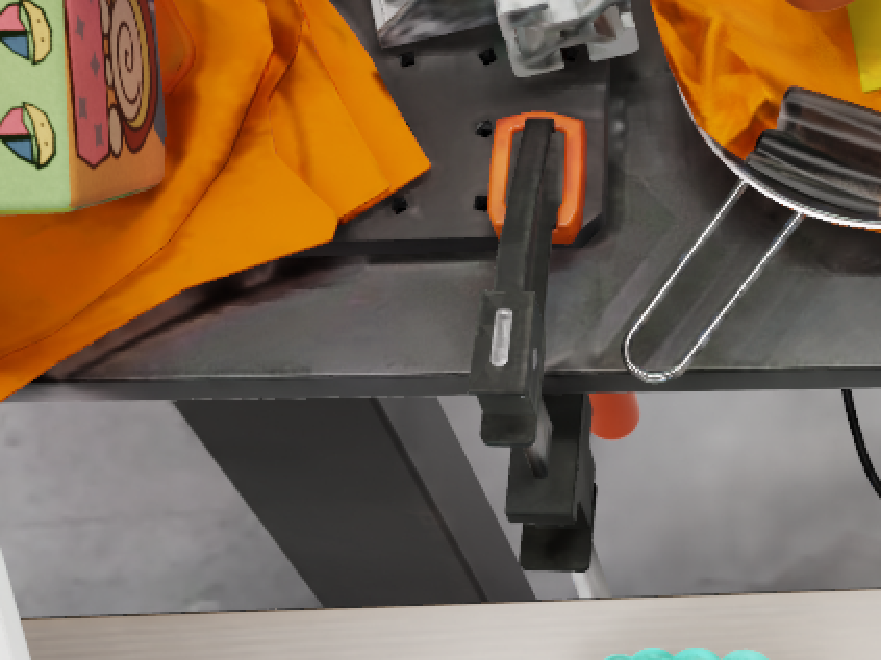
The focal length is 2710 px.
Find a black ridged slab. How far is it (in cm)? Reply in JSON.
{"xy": [815, 161], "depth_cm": 80.6}
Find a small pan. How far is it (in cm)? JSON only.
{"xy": [815, 211], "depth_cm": 79.9}
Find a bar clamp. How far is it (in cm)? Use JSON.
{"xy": [515, 340], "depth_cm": 76.6}
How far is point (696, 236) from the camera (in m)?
0.82
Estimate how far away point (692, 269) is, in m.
0.82
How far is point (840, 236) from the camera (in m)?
0.82
